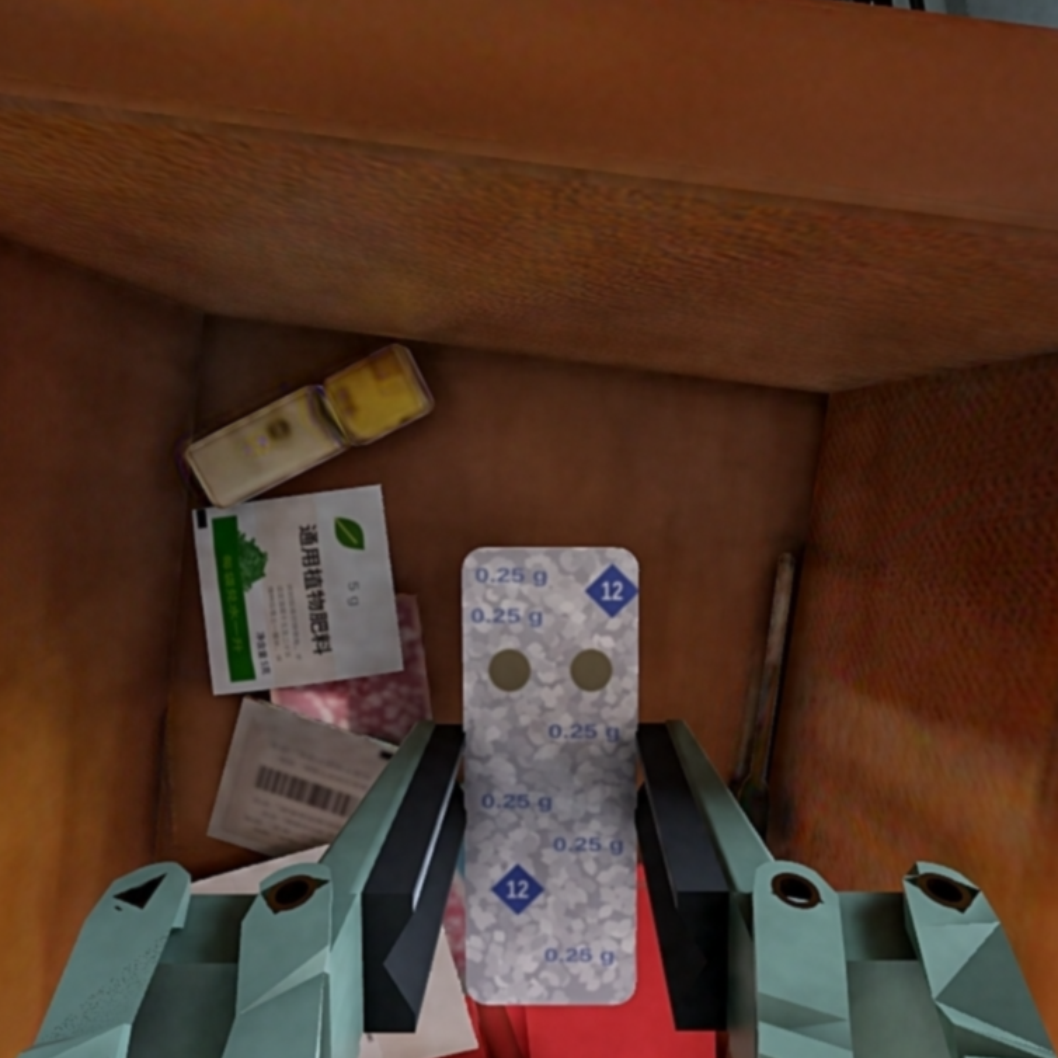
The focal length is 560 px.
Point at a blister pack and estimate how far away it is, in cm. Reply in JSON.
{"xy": [574, 619], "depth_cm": 12.5}
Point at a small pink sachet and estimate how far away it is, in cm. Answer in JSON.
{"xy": [387, 699], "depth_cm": 18.9}
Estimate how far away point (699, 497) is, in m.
0.188
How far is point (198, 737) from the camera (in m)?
0.194
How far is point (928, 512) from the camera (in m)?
0.129
